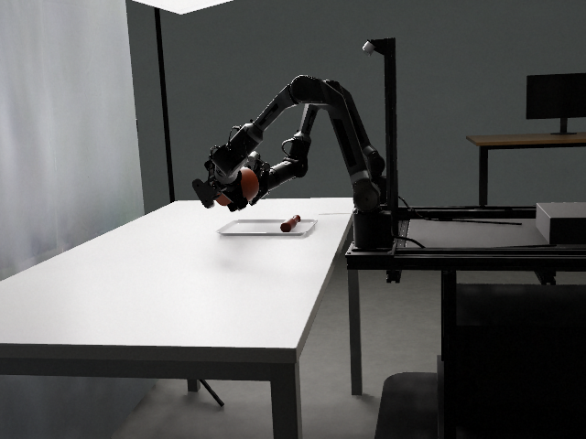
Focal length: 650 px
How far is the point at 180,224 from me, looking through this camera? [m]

1.98 m

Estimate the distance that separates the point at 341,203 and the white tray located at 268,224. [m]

0.42 m

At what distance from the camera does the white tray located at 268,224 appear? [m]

1.89 m

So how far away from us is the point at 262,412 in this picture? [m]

2.35 m

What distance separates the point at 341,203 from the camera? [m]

2.23 m

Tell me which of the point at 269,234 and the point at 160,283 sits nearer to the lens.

the point at 160,283

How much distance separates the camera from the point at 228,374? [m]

1.02 m

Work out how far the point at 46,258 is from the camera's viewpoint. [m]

1.83 m

